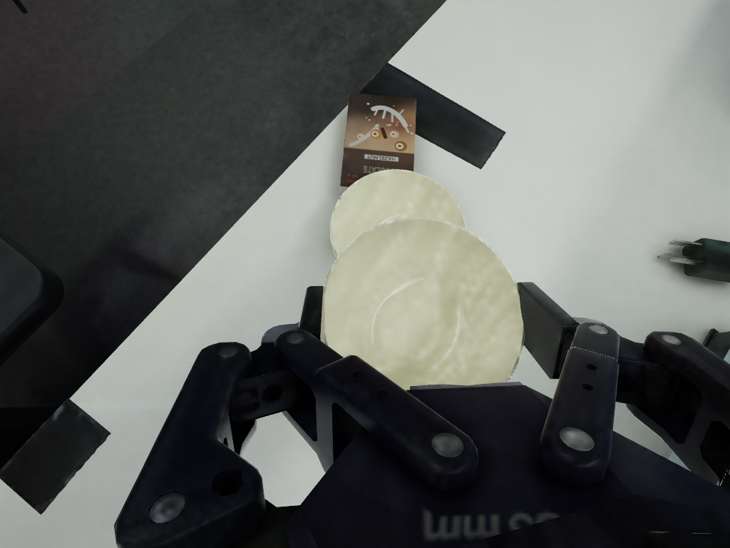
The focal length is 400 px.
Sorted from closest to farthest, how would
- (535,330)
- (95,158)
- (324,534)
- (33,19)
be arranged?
1. (324,534)
2. (535,330)
3. (95,158)
4. (33,19)

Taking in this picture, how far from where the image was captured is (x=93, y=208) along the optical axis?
110.3cm

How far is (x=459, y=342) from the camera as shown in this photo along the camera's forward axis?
0.188 m

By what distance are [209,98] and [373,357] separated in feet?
4.209

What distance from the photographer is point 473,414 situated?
0.094 m

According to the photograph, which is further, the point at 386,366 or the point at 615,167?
the point at 615,167

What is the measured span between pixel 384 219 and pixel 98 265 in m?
1.056

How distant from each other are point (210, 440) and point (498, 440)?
60 mm

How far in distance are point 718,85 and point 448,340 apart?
0.348m

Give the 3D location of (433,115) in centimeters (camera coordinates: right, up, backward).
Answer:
(5.3, 12.2, -31.1)

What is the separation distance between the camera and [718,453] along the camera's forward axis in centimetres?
10.4

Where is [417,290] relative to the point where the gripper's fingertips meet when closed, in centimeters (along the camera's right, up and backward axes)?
(0.3, 0.1, -2.0)

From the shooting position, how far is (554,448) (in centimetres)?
7.6

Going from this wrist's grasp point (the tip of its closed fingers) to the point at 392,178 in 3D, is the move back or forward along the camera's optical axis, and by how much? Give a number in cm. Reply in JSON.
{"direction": "forward", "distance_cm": 7.9}

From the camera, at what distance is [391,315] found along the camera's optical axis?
0.194m

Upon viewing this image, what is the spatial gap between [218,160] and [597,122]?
106.5 centimetres

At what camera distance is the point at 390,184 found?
10.25 inches

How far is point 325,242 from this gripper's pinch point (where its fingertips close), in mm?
114

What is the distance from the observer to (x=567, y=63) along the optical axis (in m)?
0.334

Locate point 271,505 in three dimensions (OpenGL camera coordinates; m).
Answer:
(-0.018, -0.045, -0.079)

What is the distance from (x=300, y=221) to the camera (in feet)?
0.915

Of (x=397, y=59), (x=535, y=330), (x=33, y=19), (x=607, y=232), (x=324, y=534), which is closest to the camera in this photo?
(x=324, y=534)

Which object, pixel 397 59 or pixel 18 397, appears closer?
pixel 397 59

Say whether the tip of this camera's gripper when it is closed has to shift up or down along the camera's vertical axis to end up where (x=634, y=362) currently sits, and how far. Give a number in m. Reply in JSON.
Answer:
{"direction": "down", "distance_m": 0.017}

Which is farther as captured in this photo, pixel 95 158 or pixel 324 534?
pixel 95 158

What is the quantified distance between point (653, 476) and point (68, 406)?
28.0 cm

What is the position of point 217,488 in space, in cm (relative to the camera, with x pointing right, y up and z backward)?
(-2.7, -4.0, -7.5)
